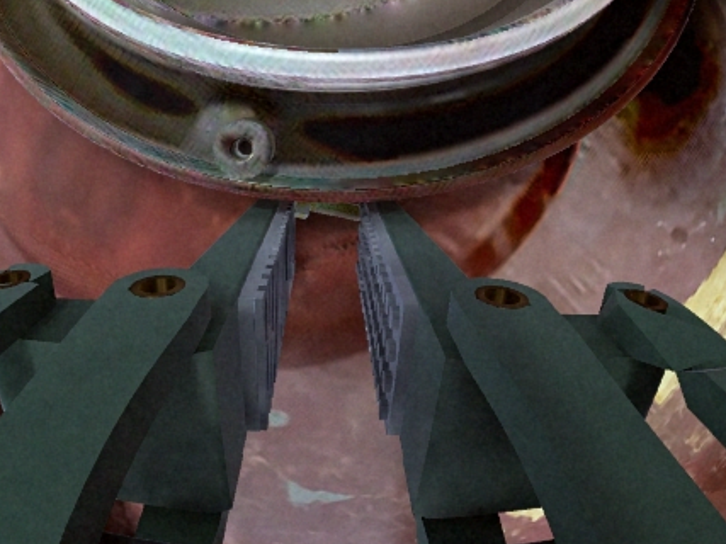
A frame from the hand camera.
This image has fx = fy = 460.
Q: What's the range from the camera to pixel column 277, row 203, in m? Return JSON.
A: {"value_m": 0.104}
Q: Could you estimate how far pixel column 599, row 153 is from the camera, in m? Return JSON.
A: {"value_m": 0.122}
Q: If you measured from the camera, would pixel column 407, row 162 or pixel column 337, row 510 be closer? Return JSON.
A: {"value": "pixel column 407, row 162"}
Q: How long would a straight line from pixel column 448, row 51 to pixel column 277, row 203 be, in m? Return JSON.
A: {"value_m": 0.052}
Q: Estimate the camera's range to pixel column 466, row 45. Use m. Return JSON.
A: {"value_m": 0.070}
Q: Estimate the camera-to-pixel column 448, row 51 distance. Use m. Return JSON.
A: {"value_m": 0.070}
